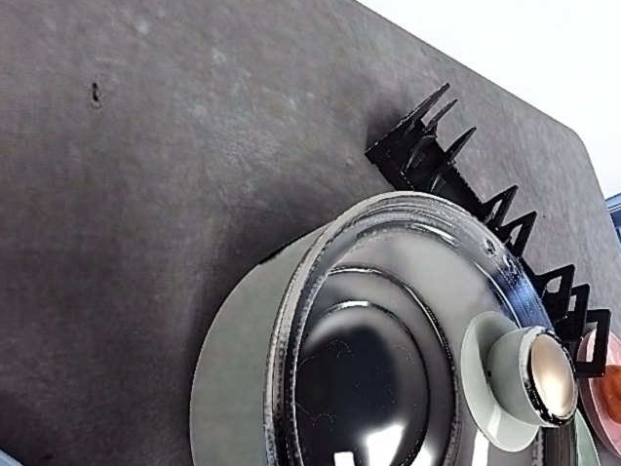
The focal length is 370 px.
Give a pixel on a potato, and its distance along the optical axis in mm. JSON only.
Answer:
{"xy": [618, 403], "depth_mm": 473}

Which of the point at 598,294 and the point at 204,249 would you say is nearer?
the point at 204,249

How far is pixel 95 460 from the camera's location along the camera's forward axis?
227mm

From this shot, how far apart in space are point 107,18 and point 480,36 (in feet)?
1.82

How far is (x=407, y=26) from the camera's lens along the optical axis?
1.915ft

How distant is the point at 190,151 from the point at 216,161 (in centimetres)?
2.2

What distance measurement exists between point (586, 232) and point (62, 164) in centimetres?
86.7

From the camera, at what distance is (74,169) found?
0.921 ft

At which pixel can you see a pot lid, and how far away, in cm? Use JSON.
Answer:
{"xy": [396, 400], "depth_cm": 15.1}

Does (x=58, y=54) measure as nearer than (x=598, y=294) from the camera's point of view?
Yes

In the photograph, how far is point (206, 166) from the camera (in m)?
0.33

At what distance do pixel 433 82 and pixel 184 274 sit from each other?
0.49 metres

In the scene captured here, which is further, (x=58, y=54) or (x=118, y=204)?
(x=58, y=54)

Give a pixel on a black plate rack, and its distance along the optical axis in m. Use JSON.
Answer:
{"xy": [416, 165], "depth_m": 0.454}

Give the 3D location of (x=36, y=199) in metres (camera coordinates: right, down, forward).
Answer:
(-0.166, -0.020, 0.264)

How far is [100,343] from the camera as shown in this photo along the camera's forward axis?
249 millimetres

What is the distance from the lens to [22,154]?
0.27 m

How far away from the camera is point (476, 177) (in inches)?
21.39

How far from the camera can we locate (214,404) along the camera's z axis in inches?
7.60

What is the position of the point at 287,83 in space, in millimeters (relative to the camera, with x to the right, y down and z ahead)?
(-15, -159, 411)
